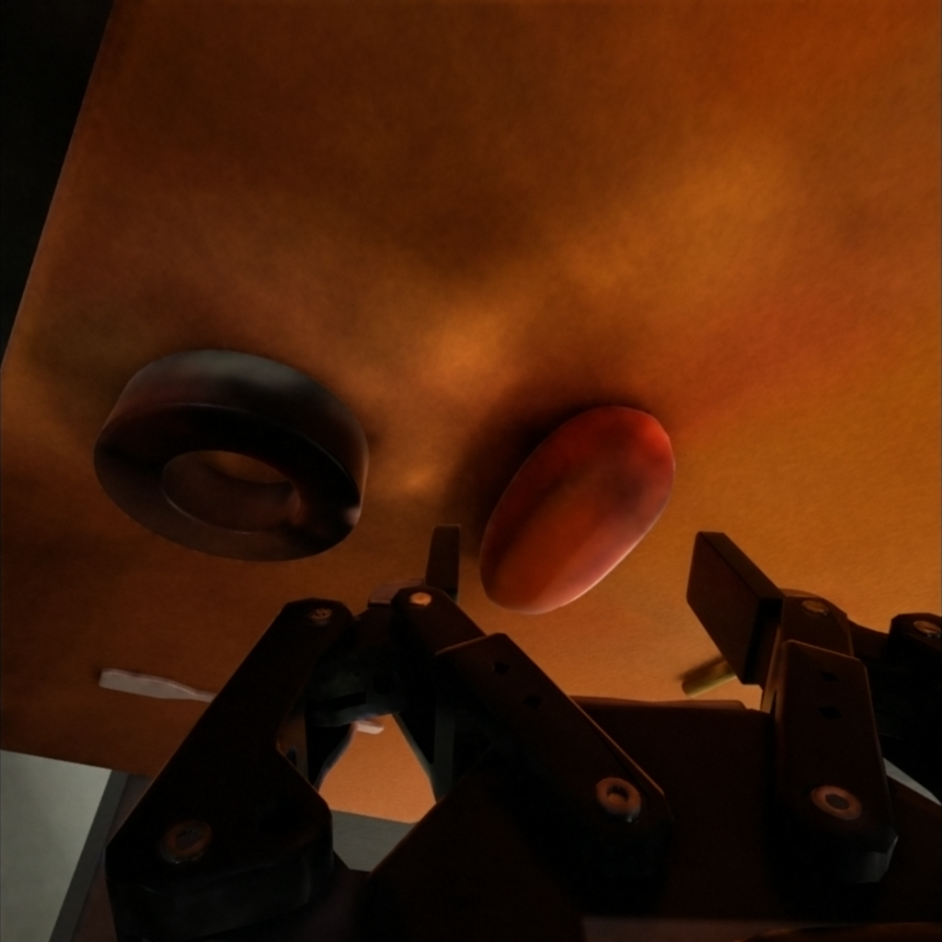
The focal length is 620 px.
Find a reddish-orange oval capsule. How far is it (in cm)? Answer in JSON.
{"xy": [557, 531], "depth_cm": 16.4}
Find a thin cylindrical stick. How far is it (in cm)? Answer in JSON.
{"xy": [707, 683], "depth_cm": 28.0}
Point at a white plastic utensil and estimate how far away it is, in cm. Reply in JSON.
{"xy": [132, 678], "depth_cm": 29.9}
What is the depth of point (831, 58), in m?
0.099
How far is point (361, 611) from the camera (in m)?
0.247
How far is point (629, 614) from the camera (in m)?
0.245
